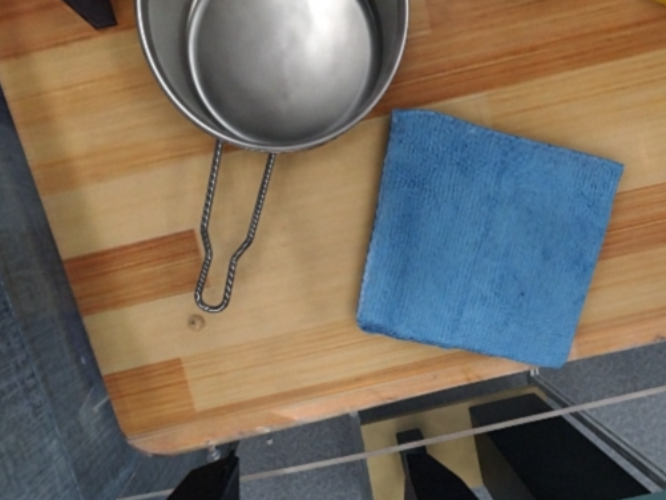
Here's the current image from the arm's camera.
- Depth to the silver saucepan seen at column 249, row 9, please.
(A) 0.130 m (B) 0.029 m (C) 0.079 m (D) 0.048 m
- (A)
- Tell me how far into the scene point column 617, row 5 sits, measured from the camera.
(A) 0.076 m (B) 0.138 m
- (B)
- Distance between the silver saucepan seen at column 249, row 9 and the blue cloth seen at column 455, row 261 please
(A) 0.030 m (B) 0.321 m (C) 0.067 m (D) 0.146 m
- (D)
